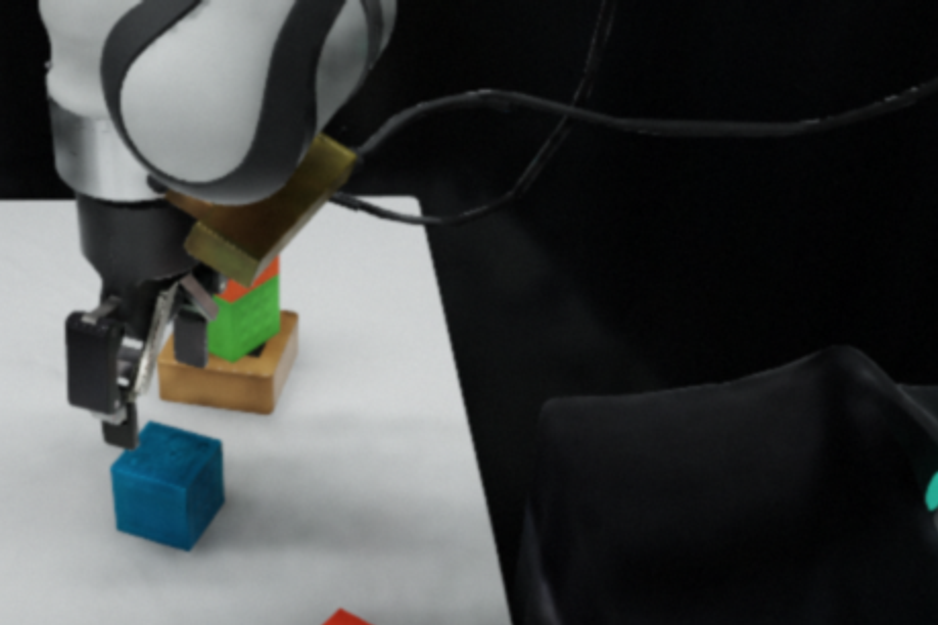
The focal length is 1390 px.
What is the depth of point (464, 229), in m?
1.57
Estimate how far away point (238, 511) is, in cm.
94.3
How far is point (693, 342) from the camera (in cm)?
168.1
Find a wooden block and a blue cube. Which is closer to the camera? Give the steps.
Wooden block: pixel (233, 382), depth ≈ 101.2 cm
Blue cube: pixel (166, 470), depth ≈ 88.7 cm
Compare the depths: 88.7 < 101.2
Closer to the camera: blue cube
